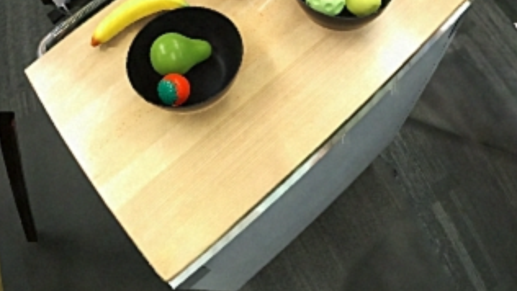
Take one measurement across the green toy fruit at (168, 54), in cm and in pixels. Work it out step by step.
Real size ≈ 7.4 cm
Opposite edges: (150, 49), (198, 62)
Apparent size = √((198 − 150)² + (62 − 49)²) = 50 px
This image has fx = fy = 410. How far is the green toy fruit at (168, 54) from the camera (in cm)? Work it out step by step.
Depth = focal length × real size ÷ apparent size = 410 × 7.4 ÷ 50 = 60.7 cm
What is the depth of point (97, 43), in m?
0.64
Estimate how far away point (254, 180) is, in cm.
53.6
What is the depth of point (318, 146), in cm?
55.4
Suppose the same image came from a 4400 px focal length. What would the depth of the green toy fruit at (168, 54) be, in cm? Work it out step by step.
Depth = focal length × real size ÷ apparent size = 4400 × 7.4 ÷ 50 = 651.2 cm
